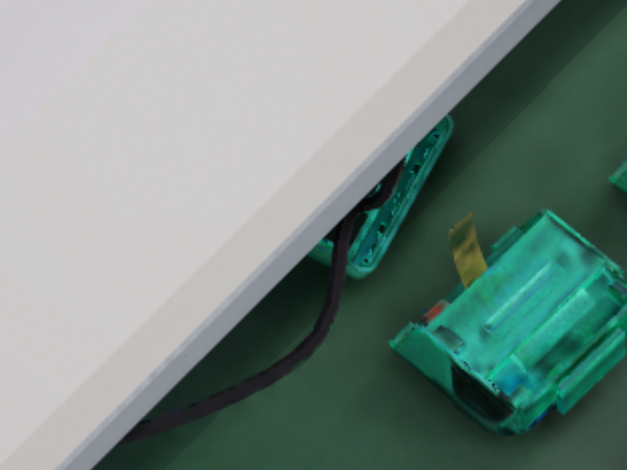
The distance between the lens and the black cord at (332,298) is 1.72 m.
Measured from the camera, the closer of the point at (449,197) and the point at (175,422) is the point at (175,422).
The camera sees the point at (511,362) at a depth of 2.08 m.
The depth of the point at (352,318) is 2.13 m.
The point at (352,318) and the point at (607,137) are 0.13 m apart.
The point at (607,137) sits 2.17 m from the camera.
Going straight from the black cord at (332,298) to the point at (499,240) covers 0.42 m.
